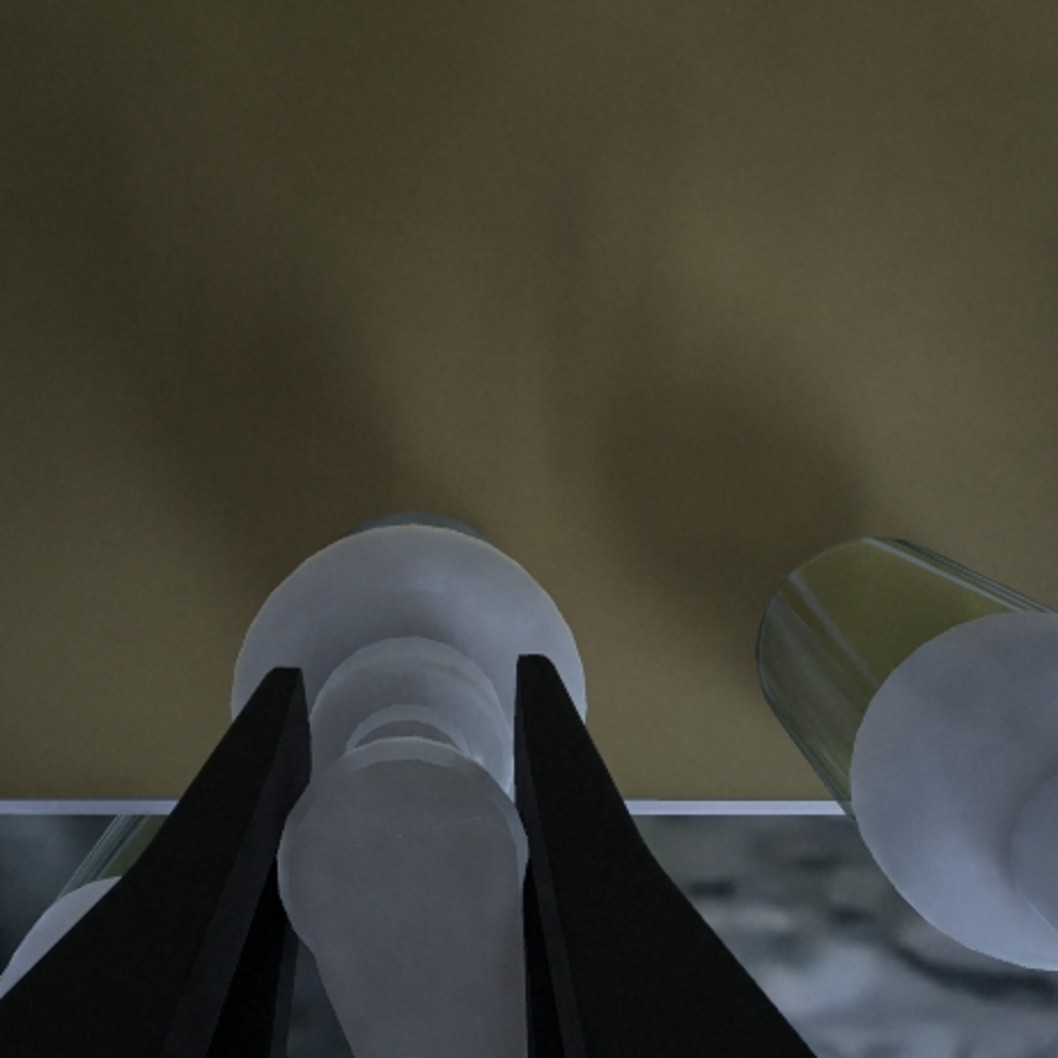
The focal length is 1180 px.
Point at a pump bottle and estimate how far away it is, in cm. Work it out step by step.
Position in the image: (971, 682)
Endpoints: (876, 862), (1044, 606)
Apparent size = √((1044 − 876)² + (862 − 606)²) = 306 px
Actual size ≈ 4.9 cm
Distance from the camera = focal length × actual size / apparent size = 1180 × 4.9 / 306 = 18.9 cm
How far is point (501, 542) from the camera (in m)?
0.27
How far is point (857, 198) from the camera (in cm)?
25.2
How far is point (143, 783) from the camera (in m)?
0.27
